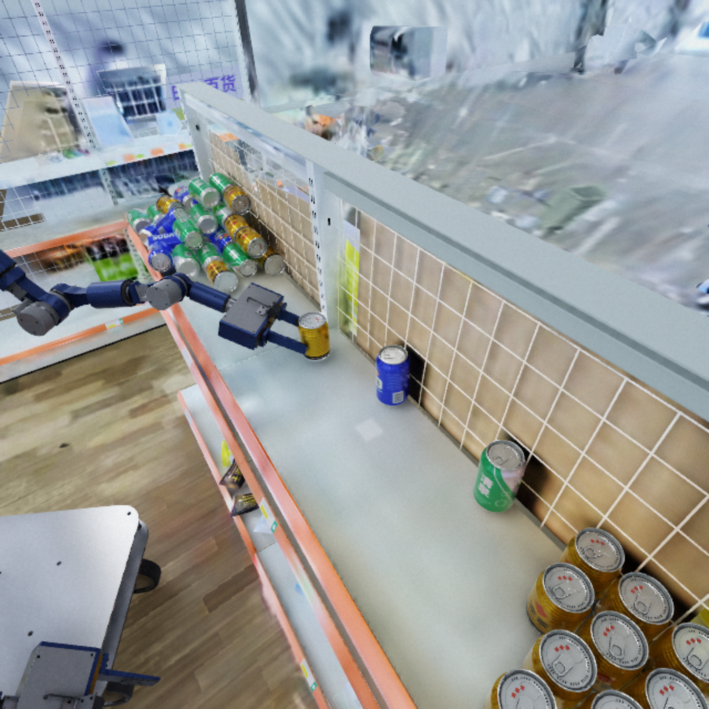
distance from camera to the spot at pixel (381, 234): 0.840m
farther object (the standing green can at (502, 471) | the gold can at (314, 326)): the gold can
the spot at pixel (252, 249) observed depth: 1.249m
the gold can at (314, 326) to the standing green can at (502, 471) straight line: 0.479m
